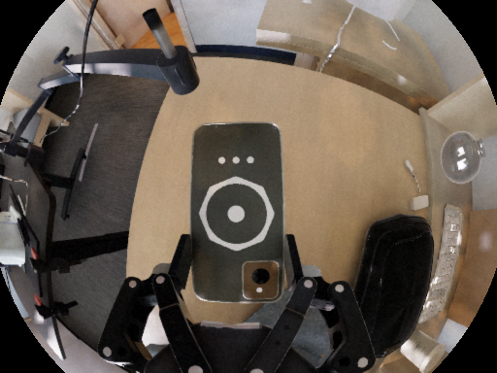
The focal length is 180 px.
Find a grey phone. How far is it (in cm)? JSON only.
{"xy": [243, 190], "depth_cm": 13.4}
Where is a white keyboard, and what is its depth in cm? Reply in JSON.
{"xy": [449, 213], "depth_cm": 21.5}
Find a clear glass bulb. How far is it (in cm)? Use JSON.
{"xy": [450, 171], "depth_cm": 20.0}
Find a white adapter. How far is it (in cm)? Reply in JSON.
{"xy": [416, 201], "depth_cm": 23.2}
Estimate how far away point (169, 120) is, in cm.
27.2
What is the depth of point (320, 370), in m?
0.049
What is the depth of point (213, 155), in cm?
13.8
